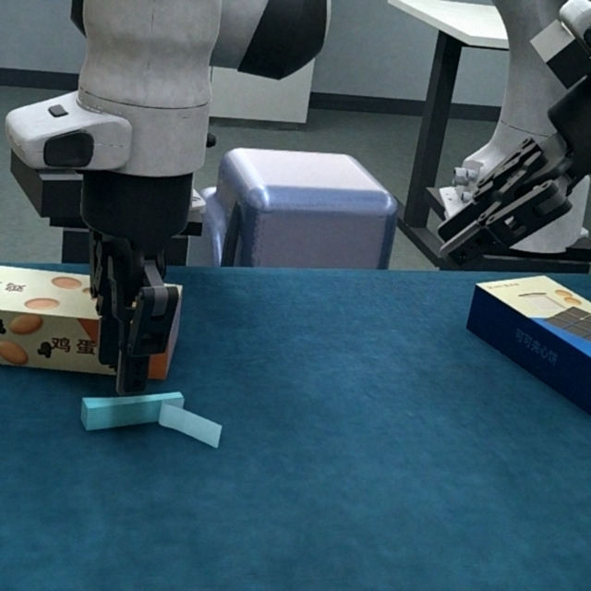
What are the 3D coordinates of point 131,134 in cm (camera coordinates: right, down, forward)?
(-10.4, -10.3, 66.2)

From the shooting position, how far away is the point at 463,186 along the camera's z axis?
1382 millimetres

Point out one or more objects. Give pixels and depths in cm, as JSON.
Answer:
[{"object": "thin paper strip", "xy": [186, 421], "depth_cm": 79.3}]

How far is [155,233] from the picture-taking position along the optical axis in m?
0.702

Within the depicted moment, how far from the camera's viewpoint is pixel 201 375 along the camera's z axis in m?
0.887

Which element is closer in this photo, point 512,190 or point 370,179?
point 512,190

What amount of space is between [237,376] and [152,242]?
0.222 metres

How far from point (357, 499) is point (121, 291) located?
22.5 centimetres

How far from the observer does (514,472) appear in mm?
812

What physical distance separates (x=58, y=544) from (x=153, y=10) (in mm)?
338

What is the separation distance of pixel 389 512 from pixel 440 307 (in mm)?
391

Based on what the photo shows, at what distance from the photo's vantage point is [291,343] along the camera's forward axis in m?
0.966

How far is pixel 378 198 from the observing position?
1333 millimetres

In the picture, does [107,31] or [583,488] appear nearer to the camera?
[107,31]

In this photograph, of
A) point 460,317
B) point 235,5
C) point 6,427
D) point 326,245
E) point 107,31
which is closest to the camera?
point 107,31

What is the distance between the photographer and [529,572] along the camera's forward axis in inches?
27.47

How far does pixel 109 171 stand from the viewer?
683 mm

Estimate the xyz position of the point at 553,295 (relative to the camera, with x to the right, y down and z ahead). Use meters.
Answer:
(0.256, 0.000, 1.030)
